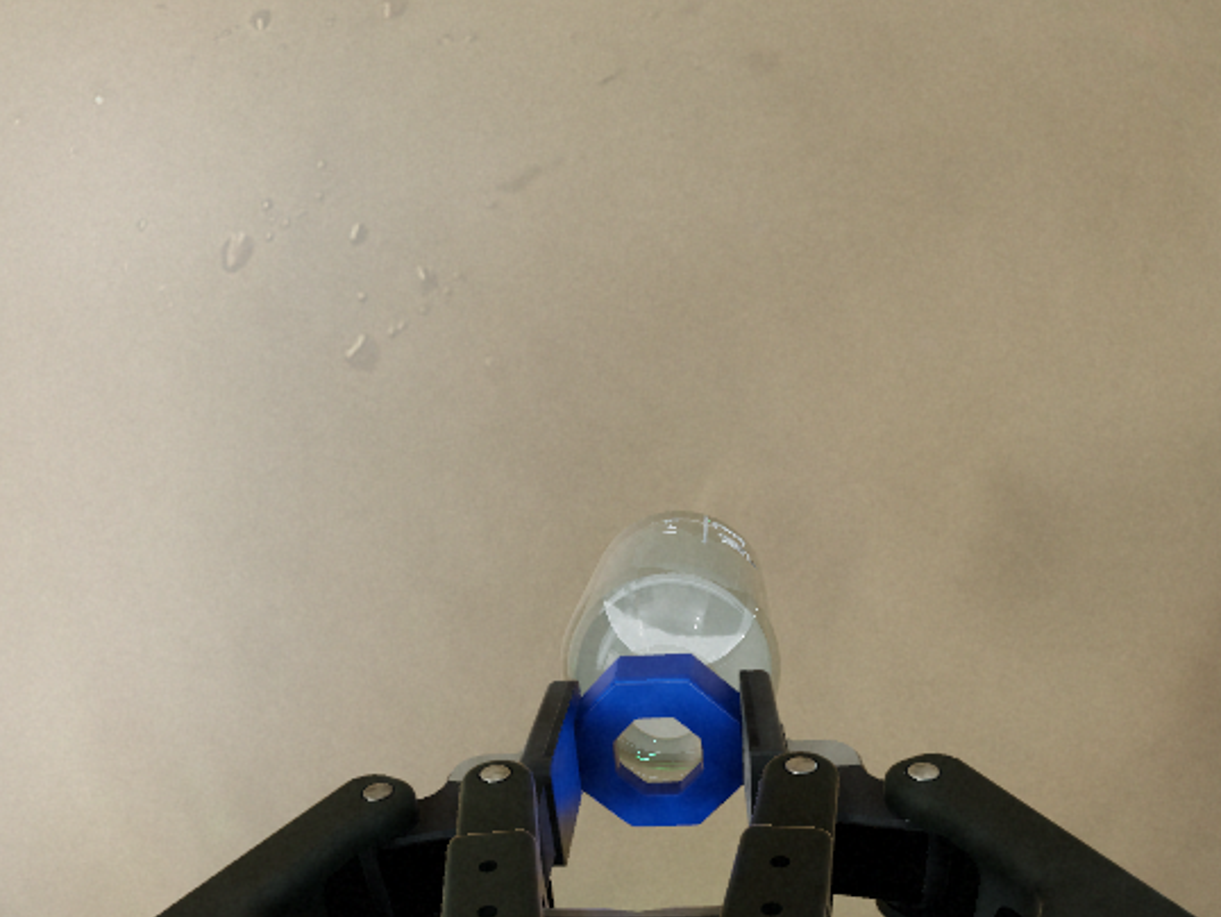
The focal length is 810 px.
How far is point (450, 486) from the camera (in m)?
0.301
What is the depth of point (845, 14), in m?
0.256
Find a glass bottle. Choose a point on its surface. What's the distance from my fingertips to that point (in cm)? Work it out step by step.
Where the fingertips would meet: at (661, 717), depth ≈ 16.9 cm
Glass bottle: at (686, 650), depth ≈ 17.7 cm
Ahead = object depth - fingertip depth = 17.7 - 16.9 = 0.8 cm
Right of the fingertips ≈ 0.5 cm
Down from the fingertips ≈ -1.4 cm
Straight-line distance = √(ahead² + right² + down²) = √(0.8² + 0.5² + (-1.4)²) = 1.7 cm
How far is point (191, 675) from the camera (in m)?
0.319
